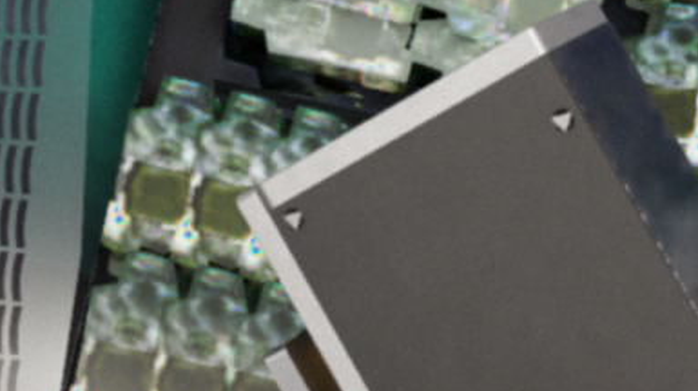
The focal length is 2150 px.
How far does the camera sit from the spot at pixel x=533, y=156? Tell me briefly.
=> Roughly 420 millimetres.
how far away is the spot at pixel x=78, y=381 from the camera in this shot
Answer in a sentence.
=> That's 608 millimetres.
Given the spot at pixel x=278, y=19 and the spot at pixel x=436, y=250, return the one closer to the camera. Answer in a sentence.
=> That's the spot at pixel x=436, y=250.
quick q: the spot at pixel x=626, y=265 under 500 millimetres from the cam?
=> Yes
In this picture, how far from the camera is the spot at pixel x=544, y=111? Answer in a sentence.
=> I'd say 417 millimetres.
